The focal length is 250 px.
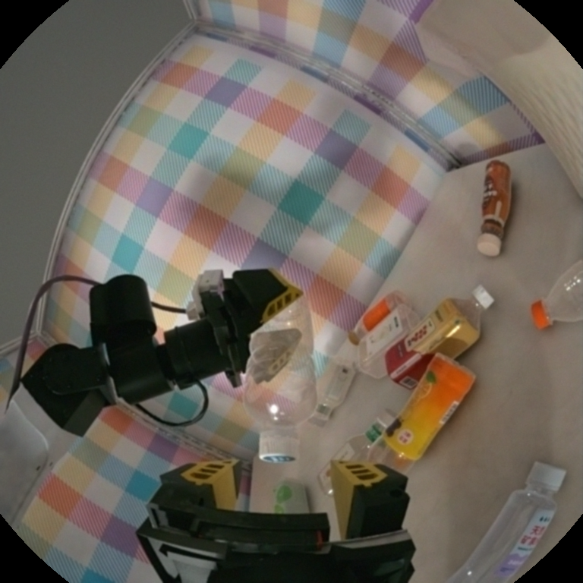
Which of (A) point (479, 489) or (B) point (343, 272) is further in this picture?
(B) point (343, 272)

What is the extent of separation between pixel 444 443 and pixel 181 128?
85.0 cm

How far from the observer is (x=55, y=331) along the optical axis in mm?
622

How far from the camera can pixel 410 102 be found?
0.488 meters

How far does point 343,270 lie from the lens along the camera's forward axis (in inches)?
24.97

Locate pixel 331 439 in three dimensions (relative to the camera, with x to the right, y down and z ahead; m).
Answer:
(0.082, 0.305, 0.453)

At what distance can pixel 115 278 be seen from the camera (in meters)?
0.220

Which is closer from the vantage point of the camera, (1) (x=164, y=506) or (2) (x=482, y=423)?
(1) (x=164, y=506)

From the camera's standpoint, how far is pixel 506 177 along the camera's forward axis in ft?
0.953

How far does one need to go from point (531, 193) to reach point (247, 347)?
19.65 inches

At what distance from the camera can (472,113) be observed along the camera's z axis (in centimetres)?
37.7

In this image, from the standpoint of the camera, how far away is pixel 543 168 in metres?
0.238

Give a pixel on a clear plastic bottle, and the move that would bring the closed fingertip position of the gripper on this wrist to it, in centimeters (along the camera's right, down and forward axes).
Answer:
(282, 354), offset (-0.4, -6.9, 5.6)

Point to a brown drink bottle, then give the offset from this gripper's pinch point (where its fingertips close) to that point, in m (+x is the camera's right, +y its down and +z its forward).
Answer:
[493, 215], offset (0.320, -0.240, 0.154)

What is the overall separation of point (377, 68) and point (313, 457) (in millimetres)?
931

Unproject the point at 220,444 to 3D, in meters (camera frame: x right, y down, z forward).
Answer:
(-0.242, 0.521, 0.729)

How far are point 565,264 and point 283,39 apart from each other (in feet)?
2.668

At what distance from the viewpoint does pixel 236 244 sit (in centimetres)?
60.9

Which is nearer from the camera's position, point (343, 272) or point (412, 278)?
point (412, 278)
